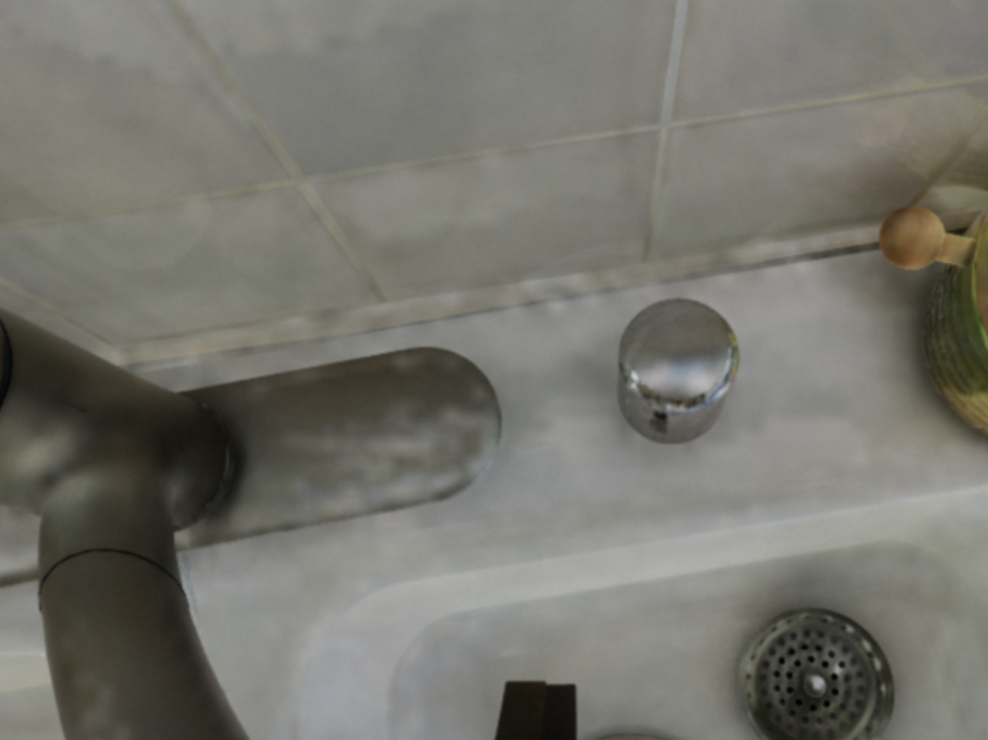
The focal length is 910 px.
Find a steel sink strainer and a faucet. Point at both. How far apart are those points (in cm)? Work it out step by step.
Steel sink strainer: at (798, 678), depth ≈ 51.9 cm
Faucet: at (55, 420), depth ≈ 23.7 cm
Difference in the image plane ≈ 31.0 cm
Depth difference = 51.9 - 23.7 = 28.2 cm
Distance = √(difference in the image plane² + depth difference²) = √(31.0² + 28.2²) = 41.9 cm
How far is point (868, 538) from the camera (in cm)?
50.5
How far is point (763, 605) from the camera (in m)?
0.541
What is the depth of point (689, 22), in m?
0.229
